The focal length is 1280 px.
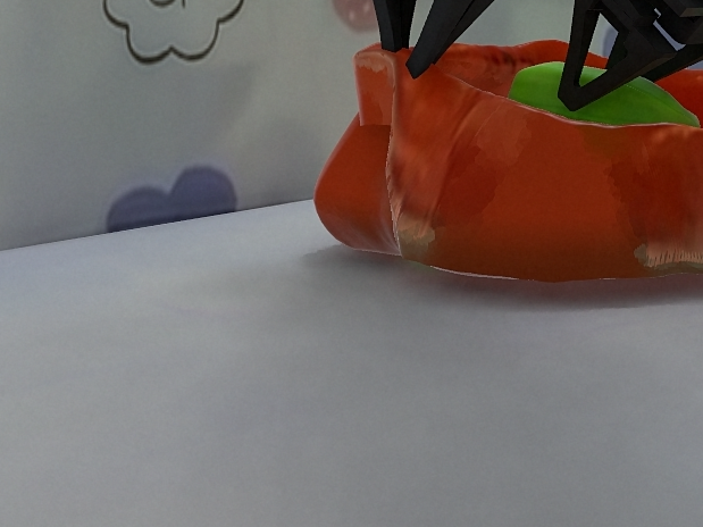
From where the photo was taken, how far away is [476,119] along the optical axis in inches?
25.33

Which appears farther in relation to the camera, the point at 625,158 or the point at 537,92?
the point at 537,92

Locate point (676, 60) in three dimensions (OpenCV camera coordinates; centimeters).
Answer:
(19.2, -12.0, 75.2)

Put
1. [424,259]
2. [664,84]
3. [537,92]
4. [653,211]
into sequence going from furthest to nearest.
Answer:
[664,84] → [537,92] → [424,259] → [653,211]

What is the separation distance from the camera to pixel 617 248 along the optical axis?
2.008 ft

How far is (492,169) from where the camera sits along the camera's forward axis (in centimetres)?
63.2

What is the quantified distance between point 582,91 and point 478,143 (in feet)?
0.417

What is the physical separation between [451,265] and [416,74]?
4.15 inches

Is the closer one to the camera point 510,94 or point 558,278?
point 558,278

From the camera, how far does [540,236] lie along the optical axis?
0.617 m

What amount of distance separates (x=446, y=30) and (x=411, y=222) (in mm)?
100

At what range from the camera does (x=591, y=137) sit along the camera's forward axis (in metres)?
0.622

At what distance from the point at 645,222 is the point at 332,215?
0.190m

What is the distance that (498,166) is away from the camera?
24.85 inches

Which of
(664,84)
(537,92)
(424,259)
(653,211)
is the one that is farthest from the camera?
(664,84)

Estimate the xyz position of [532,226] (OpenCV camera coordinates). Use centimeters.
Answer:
(8.8, -1.8, 61.9)

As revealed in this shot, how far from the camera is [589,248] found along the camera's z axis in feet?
2.011

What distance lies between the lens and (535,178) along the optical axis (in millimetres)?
623

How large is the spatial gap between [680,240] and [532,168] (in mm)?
79

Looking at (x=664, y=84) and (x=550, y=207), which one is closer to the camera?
(x=550, y=207)

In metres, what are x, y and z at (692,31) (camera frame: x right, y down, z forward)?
(0.185, -0.126, 0.692)

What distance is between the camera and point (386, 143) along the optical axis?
705 millimetres

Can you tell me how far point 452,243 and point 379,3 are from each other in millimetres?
137
